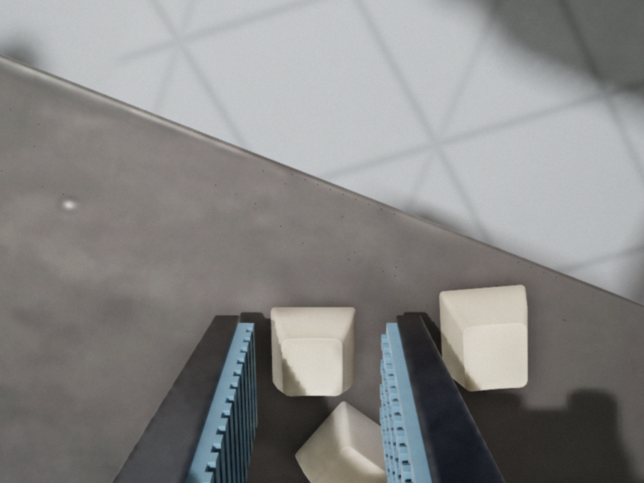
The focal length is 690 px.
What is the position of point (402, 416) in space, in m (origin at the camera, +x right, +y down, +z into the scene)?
(0.012, 0.026, 0.102)

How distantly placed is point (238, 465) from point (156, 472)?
2.7 centimetres

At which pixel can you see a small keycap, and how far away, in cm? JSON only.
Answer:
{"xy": [329, 338], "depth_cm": 14.0}

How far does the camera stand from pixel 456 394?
0.104 m

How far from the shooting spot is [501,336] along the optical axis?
0.454 ft

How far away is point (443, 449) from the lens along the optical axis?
9.1 centimetres

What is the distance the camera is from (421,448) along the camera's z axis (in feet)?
0.304

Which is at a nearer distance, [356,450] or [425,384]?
[425,384]

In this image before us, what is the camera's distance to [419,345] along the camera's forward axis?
121mm

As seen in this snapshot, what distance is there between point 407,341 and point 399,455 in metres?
0.029

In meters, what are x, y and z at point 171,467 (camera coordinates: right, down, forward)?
(-0.019, 0.028, 0.088)

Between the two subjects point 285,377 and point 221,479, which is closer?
point 221,479

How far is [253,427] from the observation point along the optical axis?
133 mm

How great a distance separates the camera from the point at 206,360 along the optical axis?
11.6 centimetres

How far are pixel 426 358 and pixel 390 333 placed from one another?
0.013 meters

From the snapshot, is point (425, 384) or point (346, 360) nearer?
point (425, 384)

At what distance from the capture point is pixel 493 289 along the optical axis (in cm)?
14.7
